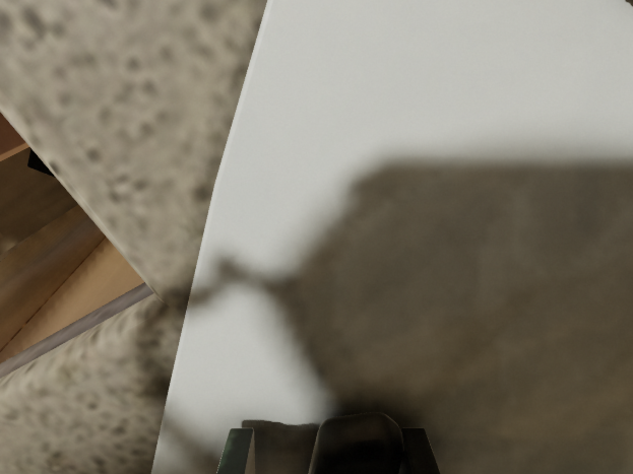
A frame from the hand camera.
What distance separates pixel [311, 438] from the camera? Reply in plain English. Close to 15.6 cm.
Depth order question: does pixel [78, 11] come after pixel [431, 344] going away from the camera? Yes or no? No.
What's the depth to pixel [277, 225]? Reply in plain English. Roughly 12.5 cm.
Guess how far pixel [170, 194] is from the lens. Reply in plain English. Its depth is about 13.1 cm.
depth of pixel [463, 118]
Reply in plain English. It's roughly 11.3 cm from the lens.
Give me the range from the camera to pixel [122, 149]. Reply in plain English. Roughly 12.6 cm from the viewpoint.
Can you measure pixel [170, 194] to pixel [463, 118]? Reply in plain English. 7.5 cm or so.
